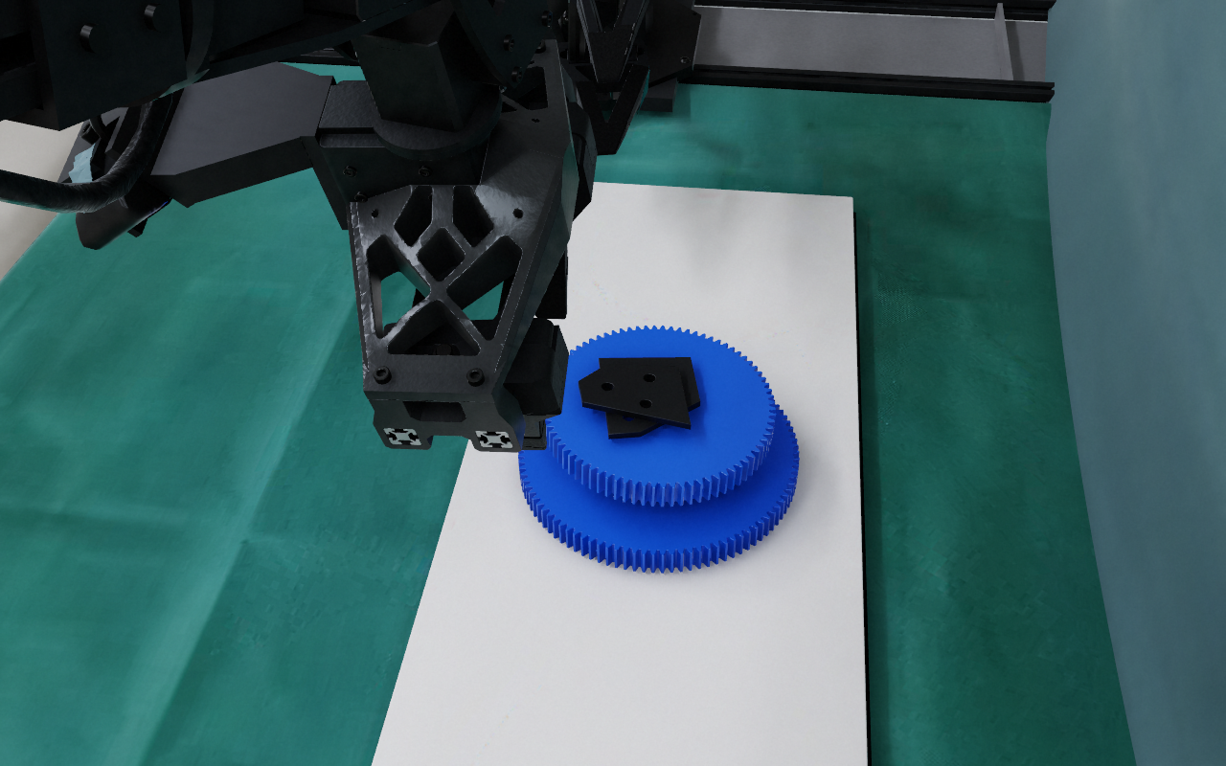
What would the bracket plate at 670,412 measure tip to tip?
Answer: I'd put the bracket plate at 670,412 at 53 mm.
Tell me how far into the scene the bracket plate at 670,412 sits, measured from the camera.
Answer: About 627 mm from the camera.
